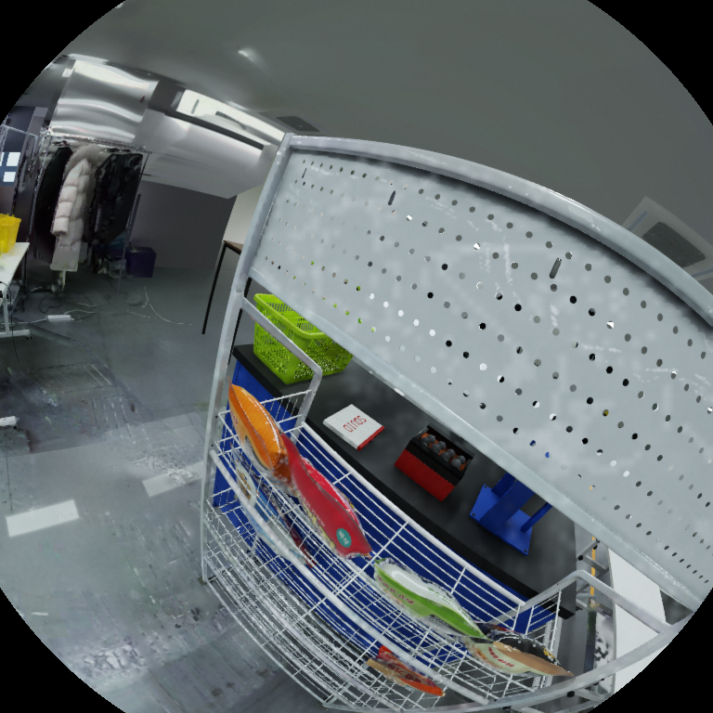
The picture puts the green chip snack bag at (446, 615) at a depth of 212mm.
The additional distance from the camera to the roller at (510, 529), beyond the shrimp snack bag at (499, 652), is 399mm.
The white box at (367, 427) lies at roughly 763mm from the camera.
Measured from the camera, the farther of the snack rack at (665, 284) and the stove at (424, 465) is the stove.
